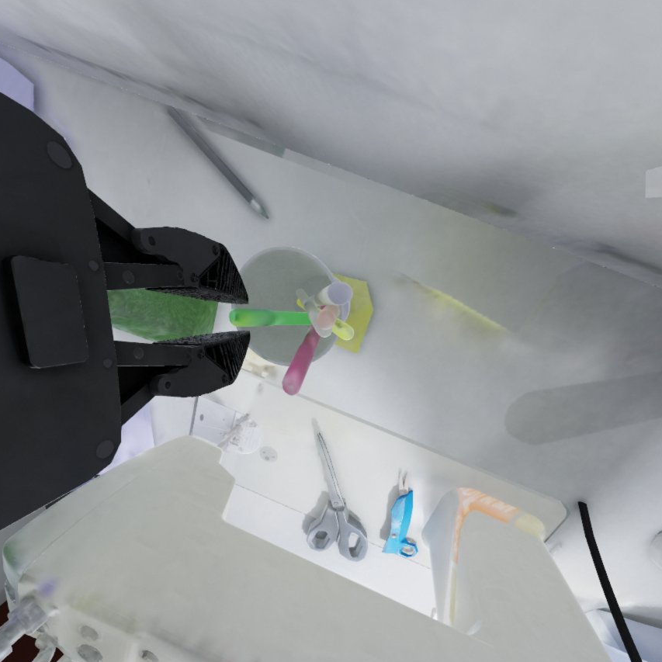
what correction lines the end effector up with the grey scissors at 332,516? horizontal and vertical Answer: Right: 4.4 centimeters, then down: 25.9 centimeters
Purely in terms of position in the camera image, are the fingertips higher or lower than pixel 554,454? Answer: Higher
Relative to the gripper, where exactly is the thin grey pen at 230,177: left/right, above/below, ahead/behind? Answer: Left: 4.7 centimeters, then up: 13.4 centimeters, then forward: 8.6 centimeters
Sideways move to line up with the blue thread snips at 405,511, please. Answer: Right: 13.7 centimeters
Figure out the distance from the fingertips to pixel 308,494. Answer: 28.0 centimeters
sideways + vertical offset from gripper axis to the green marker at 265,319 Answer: Right: 1.0 centimeters, then down: 0.1 centimeters
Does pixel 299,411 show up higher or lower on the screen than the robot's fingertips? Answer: Lower
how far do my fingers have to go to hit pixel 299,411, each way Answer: Right: 0.4 centimeters, then down: 11.5 centimeters, then forward: 12.5 centimeters
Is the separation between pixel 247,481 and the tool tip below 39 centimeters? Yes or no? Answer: Yes
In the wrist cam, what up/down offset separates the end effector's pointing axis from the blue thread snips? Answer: Down: 23.8 centimeters
